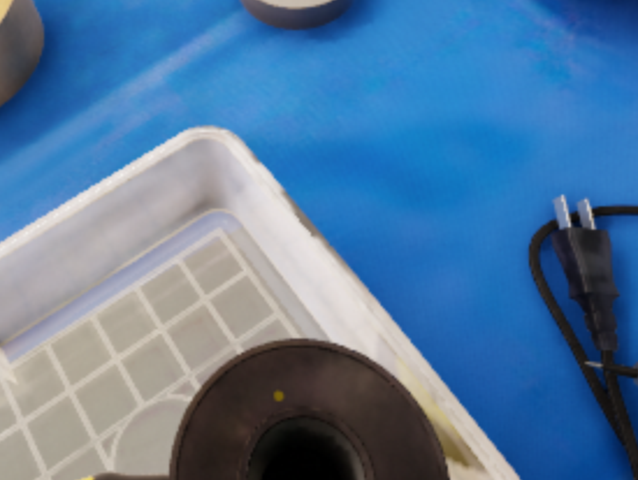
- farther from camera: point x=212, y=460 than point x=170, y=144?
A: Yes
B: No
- B
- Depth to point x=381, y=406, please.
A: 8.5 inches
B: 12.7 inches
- A
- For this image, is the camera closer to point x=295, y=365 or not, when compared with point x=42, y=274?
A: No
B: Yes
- B
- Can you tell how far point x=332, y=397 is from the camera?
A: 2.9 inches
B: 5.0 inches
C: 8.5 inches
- C
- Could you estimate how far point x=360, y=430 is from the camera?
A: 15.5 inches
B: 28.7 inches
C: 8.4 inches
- C
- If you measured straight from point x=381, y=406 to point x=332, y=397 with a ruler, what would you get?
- 0.6 inches
